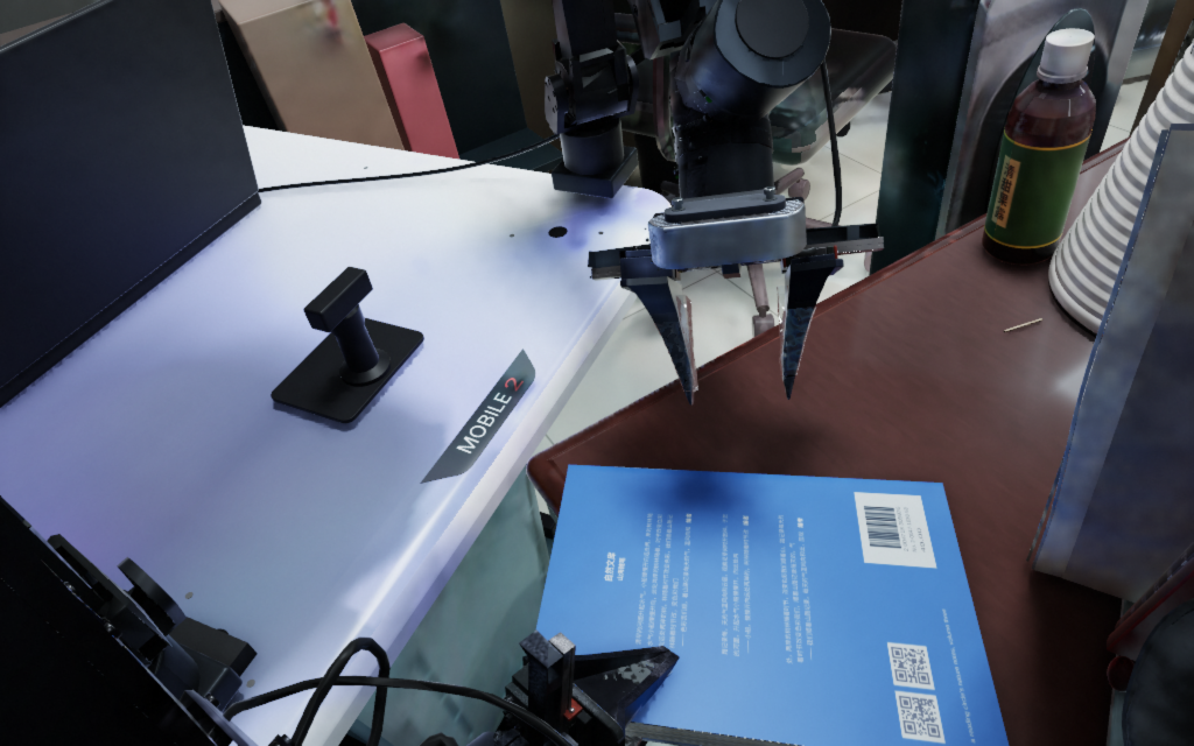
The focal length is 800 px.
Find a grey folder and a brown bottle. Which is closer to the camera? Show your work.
Grey folder: pixel (1152, 252), depth ≈ 24.0 cm
Brown bottle: pixel (1039, 163), depth ≈ 57.8 cm
Comparison: 24.0 < 57.8
Answer: grey folder
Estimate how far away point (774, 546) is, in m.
0.456
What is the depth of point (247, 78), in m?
1.455
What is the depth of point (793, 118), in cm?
140.5
